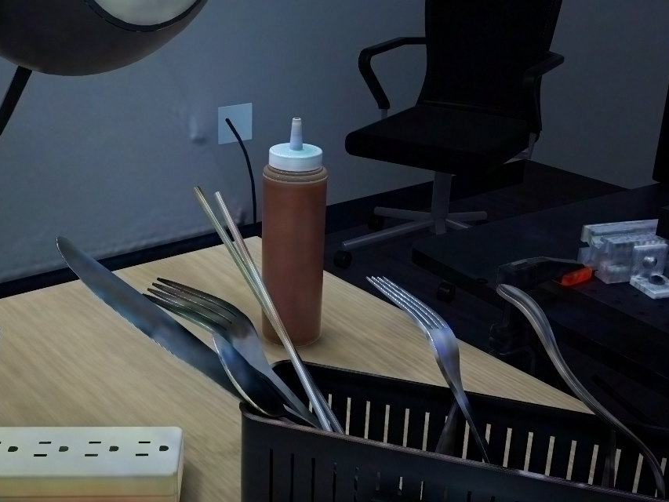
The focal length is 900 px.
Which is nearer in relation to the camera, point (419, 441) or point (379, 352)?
point (419, 441)

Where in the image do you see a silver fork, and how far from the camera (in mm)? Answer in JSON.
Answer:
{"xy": [215, 307], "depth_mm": 429}

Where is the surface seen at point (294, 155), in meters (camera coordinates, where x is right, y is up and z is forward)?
(-0.029, 0.069, 0.649)

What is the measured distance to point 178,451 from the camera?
1.707ft

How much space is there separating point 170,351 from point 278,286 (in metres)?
0.290

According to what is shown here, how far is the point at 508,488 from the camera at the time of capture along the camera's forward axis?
1.227 feet

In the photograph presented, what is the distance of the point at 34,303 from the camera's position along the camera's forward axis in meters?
0.751

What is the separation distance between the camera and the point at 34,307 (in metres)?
0.744

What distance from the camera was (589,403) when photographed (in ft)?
1.346

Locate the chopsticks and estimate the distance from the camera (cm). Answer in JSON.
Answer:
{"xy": [316, 402], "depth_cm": 43.3}

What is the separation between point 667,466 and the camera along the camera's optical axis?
413 millimetres

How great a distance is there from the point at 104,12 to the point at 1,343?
1.646 ft

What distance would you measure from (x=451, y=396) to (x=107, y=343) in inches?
13.66

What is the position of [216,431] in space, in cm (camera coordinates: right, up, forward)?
(-7.8, -11.8, 58.8)

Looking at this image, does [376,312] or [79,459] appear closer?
[79,459]

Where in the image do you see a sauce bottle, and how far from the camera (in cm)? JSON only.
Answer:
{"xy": [304, 223], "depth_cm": 66.1}

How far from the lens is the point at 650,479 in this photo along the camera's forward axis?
0.417 meters

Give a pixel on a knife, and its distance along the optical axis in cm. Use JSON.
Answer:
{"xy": [123, 296], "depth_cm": 39.0}

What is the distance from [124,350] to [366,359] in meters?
0.185

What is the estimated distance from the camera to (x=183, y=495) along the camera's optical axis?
0.524 metres

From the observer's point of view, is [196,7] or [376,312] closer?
[196,7]
